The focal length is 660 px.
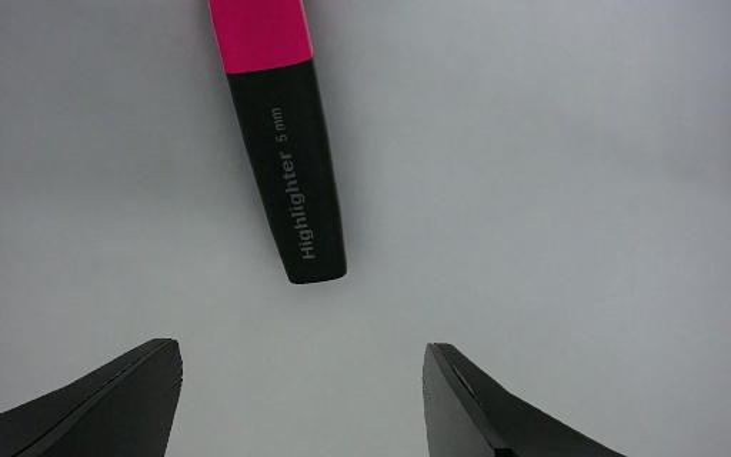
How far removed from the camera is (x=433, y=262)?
0.748ft

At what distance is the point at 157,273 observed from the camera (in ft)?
0.758

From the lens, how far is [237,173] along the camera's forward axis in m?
0.212

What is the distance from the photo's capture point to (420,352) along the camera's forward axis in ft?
0.813

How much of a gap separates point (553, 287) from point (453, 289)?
3.5cm

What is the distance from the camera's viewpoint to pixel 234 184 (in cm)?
21.4

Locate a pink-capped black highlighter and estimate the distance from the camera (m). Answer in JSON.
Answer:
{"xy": [271, 124], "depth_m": 0.186}

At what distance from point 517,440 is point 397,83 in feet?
0.428

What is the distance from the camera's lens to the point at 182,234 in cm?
22.3

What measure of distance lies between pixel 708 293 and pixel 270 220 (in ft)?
0.514

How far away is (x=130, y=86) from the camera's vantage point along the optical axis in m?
0.198

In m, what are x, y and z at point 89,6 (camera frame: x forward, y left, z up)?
(0.186, 0.078, 0.063)

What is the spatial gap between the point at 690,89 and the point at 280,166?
125 mm

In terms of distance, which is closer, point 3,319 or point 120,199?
point 120,199

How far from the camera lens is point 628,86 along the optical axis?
0.646 ft

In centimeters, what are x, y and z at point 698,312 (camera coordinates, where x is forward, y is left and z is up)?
(23.8, -12.1, -3.0)

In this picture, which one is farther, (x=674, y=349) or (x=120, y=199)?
(x=674, y=349)

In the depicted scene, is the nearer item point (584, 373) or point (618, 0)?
point (618, 0)
